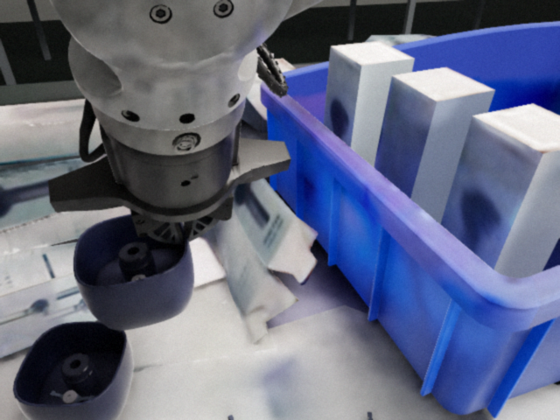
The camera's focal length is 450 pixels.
As for the spot at pixel (486, 415) and the spot at pixel (197, 334), the farther away is the spot at pixel (197, 334).
The actual distance between the flattened carton located at (287, 240) and the spot at pixel (238, 43) is close to 32.4 cm.
Of the flattened carton located at (287, 240) and the spot at pixel (238, 43), nearest the camera position is the spot at pixel (238, 43).
The z-distance from the camera to the spot at pixel (241, 342) is 46.7 cm.
In this image, the spot at pixel (424, 367) is behind the spot at pixel (526, 150) by roughly 9.5 cm.
The estimated depth of the spot at pixel (431, 50) from the camera is 64.4 cm.
